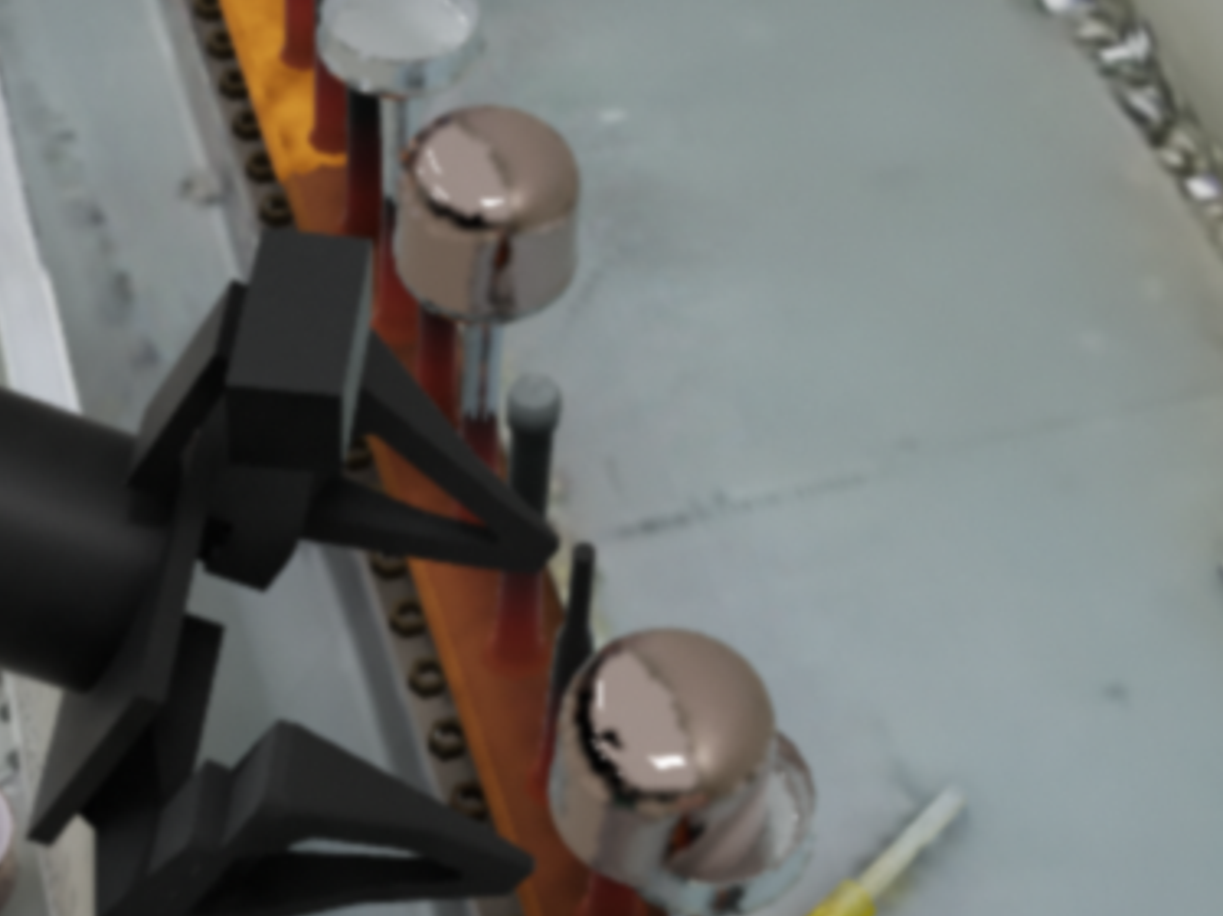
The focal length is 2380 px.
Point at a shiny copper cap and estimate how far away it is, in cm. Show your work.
Location: (652, 780)
Edges: (662, 628), (662, 866)
Size in the image = 866 − 628 = 238 px
True size ≈ 5.6 cm
Depth = focal length × true size ÷ size in the image = 2380 × 5.6 ÷ 238 = 56.0 cm
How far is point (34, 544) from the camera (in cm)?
49.1
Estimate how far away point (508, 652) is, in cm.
77.9
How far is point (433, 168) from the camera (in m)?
0.683
